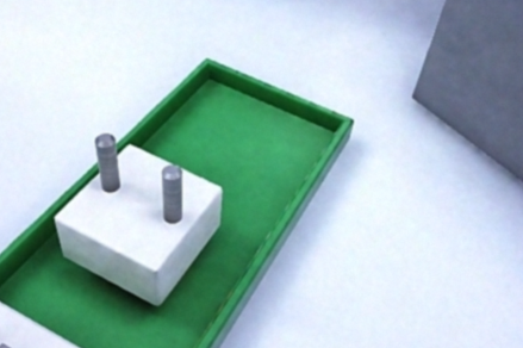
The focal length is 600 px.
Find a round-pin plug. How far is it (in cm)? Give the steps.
Pixel: (153, 234)
Edge pixels: (82, 190), (200, 252)
Apparent size = √((200 - 82)² + (252 - 190)²) = 133 px
True size ≈ 2.9 cm
Distance from the camera = focal length · true size / apparent size = 600 · 2.9 / 133 = 13.1 cm
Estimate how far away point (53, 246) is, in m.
0.143
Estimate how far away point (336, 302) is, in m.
0.147
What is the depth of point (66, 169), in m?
0.164
